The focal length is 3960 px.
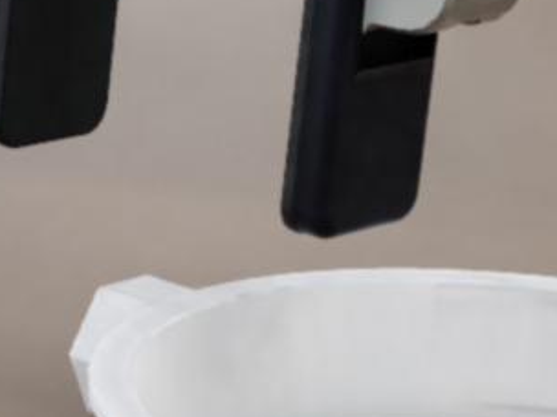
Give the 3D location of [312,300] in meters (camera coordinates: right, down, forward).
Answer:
(0.004, 0.012, 0.517)

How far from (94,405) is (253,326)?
5.3 centimetres

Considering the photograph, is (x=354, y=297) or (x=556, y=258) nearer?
(x=354, y=297)

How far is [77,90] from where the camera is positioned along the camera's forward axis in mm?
523

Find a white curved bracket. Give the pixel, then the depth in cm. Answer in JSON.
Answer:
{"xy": [367, 344], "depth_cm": 52.3}

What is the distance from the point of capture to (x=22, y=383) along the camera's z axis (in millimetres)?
532

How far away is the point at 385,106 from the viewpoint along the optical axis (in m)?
0.489

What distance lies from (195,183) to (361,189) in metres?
0.162

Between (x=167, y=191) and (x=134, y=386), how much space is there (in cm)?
16.4

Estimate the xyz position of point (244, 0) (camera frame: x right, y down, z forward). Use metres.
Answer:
(-0.007, -0.043, 0.812)

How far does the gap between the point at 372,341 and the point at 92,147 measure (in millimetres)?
153

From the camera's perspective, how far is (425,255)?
61.9cm

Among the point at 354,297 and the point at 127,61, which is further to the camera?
the point at 127,61

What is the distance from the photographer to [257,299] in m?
0.510

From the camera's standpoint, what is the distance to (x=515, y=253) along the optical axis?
2.055ft

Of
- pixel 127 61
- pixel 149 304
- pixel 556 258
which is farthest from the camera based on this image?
pixel 127 61

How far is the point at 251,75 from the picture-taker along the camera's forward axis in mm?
739

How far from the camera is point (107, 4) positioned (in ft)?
1.718
